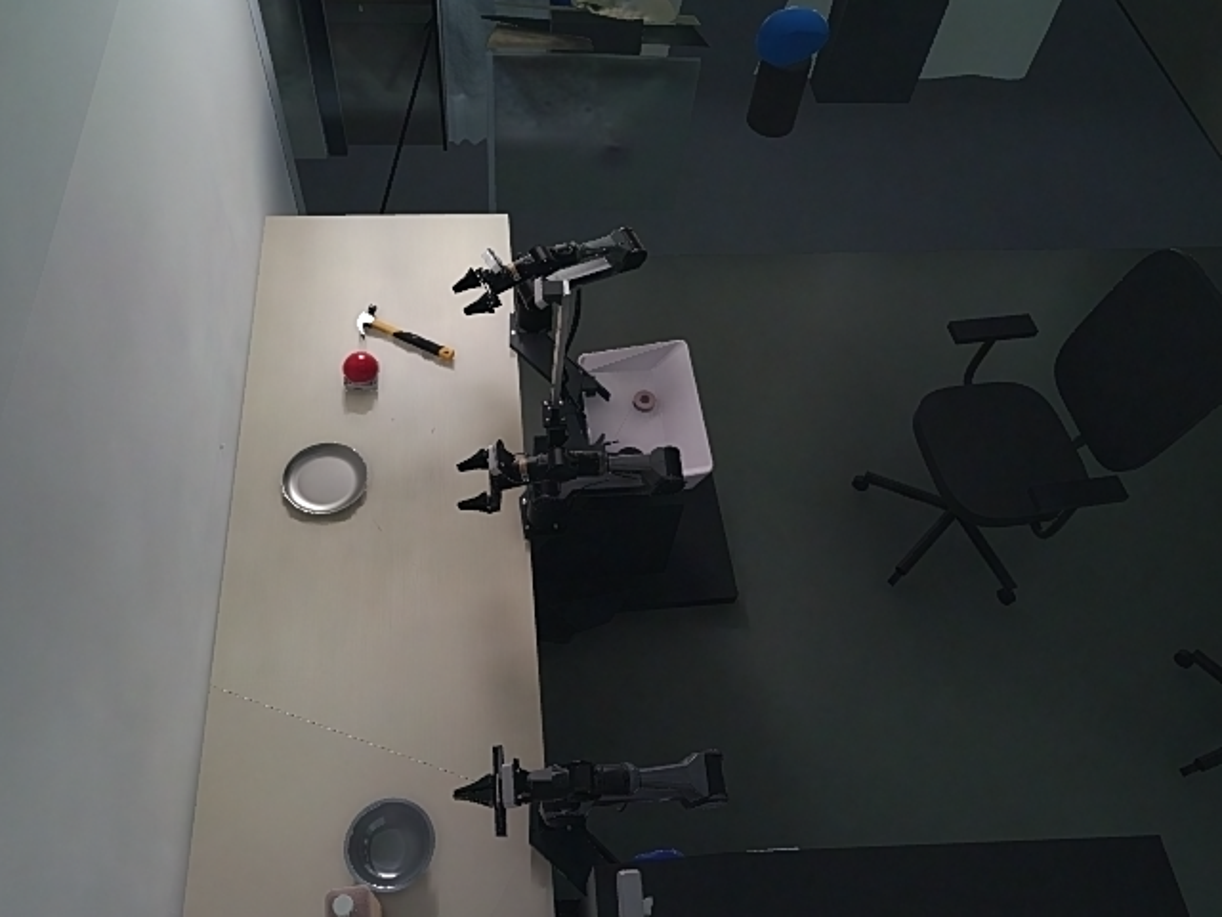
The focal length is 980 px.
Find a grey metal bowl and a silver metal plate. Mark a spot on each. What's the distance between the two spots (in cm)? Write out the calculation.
Grey metal bowl: at (401, 845), depth ≈ 192.2 cm
Silver metal plate: at (319, 472), depth ≈ 236.8 cm
Gap across the image ≈ 78.4 cm
Depth gap = 236.8 − 192.2 = 44.6 cm
Distance = √(gap across the image² + depth gap²) = √(78.4² + 44.6²) = 90.2 cm
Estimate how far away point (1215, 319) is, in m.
2.447
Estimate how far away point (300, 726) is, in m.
2.032
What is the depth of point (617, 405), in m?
2.588
